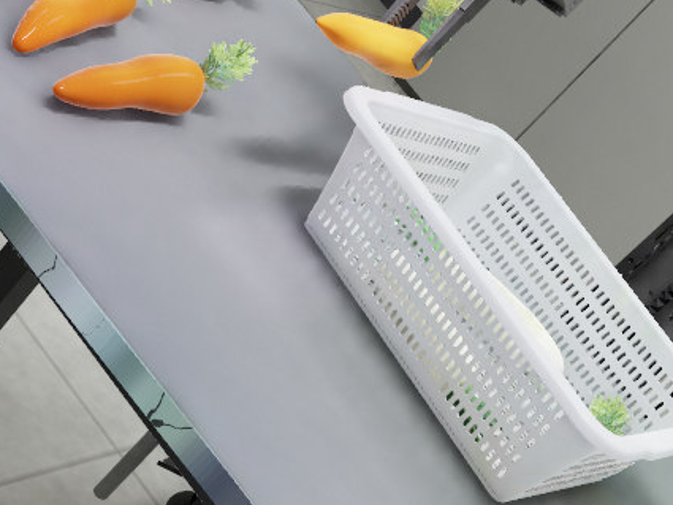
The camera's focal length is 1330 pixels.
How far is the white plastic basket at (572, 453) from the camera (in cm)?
95.9
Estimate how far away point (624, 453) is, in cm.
86.8
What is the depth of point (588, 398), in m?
1.103
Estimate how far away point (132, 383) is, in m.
0.748
